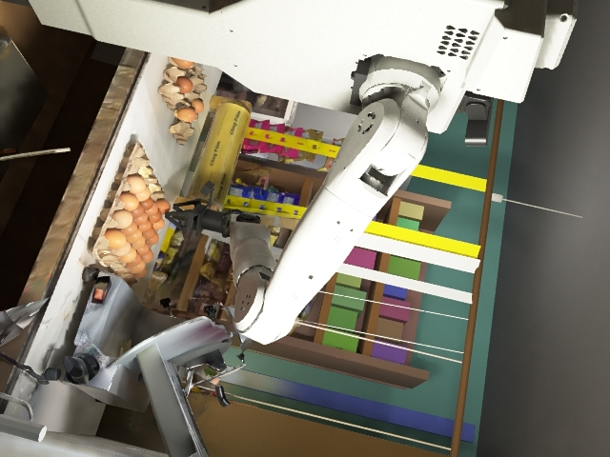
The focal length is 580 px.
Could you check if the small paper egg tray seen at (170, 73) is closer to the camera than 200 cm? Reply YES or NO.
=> YES.
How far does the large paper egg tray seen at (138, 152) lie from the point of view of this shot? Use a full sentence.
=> From where the picture was taken, the large paper egg tray seen at (138, 152) is about 135 cm away.
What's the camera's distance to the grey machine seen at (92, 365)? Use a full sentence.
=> The distance from the camera to the grey machine seen at (92, 365) comes out to 120 cm.
